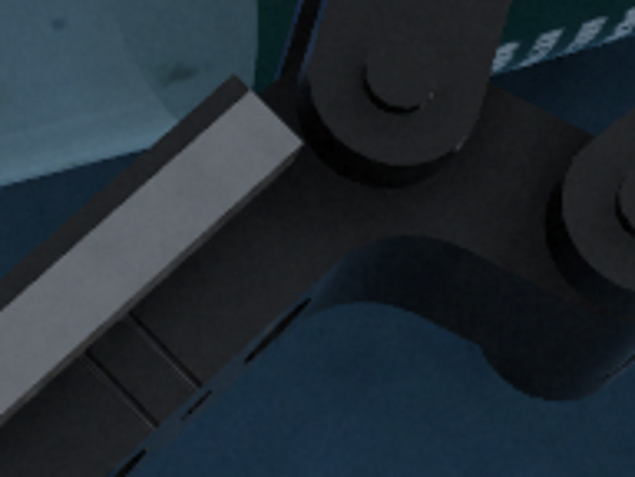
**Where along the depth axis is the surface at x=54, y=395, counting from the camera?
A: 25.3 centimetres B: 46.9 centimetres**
A: 25.3 centimetres

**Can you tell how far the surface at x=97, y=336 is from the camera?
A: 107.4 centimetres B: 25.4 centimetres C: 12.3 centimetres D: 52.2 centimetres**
B: 25.4 centimetres

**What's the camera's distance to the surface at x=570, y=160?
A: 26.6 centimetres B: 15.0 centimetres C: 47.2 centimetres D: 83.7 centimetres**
A: 26.6 centimetres

